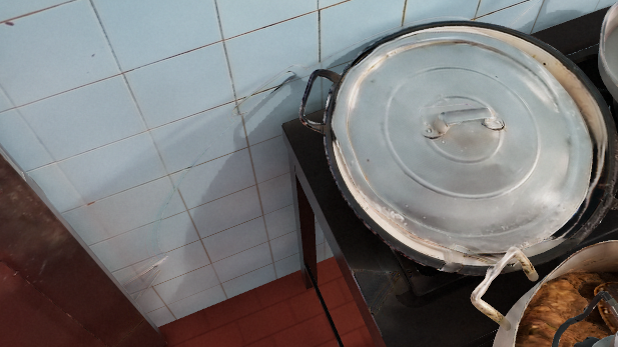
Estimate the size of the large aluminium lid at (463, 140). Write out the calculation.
Physical span ≈ 39.0 cm
Edges: (353, 67), (573, 213)
Span in pixels = √((573 - 353)² + (213 - 67)²) = 264 px
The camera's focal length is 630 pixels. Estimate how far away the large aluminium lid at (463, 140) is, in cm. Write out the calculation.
Distance from the camera = focal length · physical span / span in pixels = 630 · 39.0 / 264 = 93.1 cm
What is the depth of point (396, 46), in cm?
102.1
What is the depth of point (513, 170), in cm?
91.3
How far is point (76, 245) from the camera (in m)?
1.100
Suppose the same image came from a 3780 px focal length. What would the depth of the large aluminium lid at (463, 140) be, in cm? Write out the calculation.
Distance from the camera = focal length · physical span / span in pixels = 3780 · 39.0 / 264 = 558.4 cm
